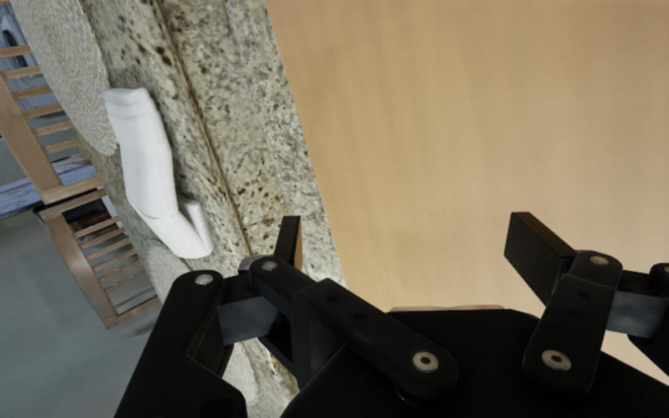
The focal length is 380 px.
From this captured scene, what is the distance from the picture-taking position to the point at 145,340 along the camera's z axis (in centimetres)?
131.3

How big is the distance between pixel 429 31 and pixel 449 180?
0.113 metres

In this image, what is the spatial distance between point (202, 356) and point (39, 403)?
145.6 centimetres

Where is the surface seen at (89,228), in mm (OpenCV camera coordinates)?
(-842, 67, 1299)

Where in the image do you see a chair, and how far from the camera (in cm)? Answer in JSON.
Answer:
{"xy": [34, 164], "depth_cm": 91.7}

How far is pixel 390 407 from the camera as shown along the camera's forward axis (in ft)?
0.238

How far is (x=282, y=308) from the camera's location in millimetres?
103

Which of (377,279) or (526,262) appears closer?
(526,262)

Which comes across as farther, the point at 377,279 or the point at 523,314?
the point at 377,279

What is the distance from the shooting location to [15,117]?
0.894m

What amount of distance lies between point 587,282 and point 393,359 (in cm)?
6.0

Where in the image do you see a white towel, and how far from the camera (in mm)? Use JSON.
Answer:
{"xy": [145, 190], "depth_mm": 458}

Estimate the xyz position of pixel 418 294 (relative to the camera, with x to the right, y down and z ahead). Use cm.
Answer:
(8.7, 8.9, 39.4)

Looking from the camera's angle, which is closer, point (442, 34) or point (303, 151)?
point (442, 34)

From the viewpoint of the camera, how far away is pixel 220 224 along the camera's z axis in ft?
1.599

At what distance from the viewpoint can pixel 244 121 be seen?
0.506 m

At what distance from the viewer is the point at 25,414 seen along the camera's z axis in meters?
1.111

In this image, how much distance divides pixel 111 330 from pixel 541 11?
1.642 m

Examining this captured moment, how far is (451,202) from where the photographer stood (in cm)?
31.7
